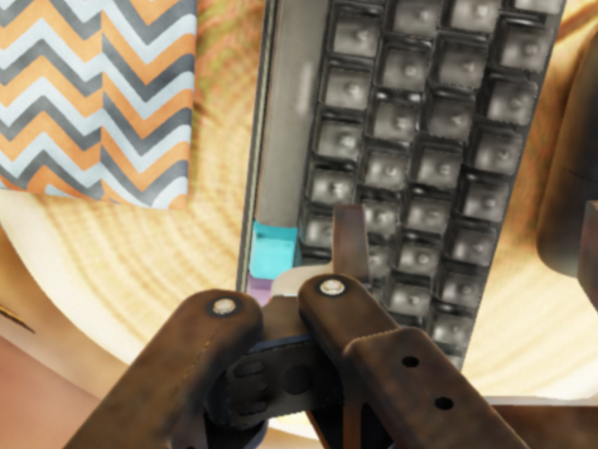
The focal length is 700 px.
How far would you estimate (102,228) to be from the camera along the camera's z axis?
30.5cm

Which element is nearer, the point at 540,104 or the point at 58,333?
the point at 540,104

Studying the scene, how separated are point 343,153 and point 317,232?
34mm

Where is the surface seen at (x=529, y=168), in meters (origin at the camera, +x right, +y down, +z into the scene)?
(0.096, -0.023, 0.289)

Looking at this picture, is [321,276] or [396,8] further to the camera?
[396,8]

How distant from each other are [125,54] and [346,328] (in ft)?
0.600

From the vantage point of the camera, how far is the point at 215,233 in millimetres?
307

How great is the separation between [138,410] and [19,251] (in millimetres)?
244

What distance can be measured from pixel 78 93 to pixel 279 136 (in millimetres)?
78

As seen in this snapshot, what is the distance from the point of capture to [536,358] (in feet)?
1.081

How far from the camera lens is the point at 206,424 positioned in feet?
0.409

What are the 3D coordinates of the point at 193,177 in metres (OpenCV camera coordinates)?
(-0.044, -0.020, 0.295)

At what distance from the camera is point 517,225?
0.300m

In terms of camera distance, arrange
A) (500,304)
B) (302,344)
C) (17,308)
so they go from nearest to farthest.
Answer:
(302,344)
(500,304)
(17,308)

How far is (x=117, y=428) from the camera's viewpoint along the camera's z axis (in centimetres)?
9.1

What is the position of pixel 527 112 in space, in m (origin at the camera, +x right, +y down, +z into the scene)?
(0.080, -0.039, 0.240)

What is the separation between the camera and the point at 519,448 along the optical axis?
7.9 centimetres

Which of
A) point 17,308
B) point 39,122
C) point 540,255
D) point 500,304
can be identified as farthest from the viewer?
point 17,308

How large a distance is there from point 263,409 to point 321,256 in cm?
15.9

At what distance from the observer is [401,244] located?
27.0cm

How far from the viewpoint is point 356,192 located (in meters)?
0.269

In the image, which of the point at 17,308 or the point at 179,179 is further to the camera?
the point at 17,308

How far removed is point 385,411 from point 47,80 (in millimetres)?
217
